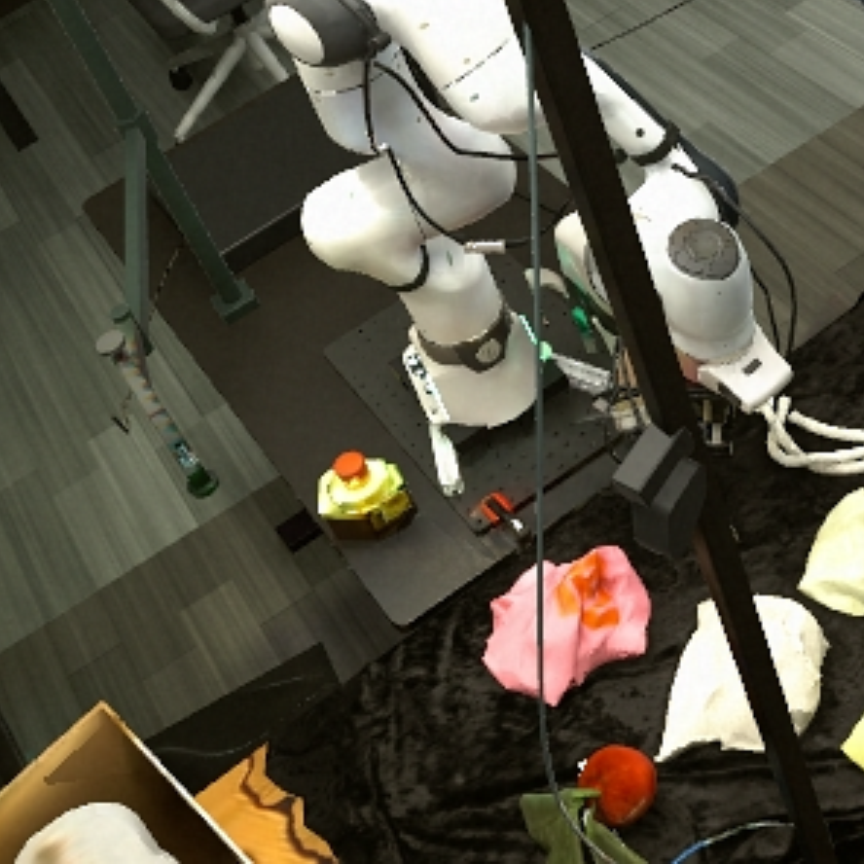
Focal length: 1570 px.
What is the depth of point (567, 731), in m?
1.681
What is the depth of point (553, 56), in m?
0.788
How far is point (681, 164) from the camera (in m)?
1.592
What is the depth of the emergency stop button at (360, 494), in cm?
203.8
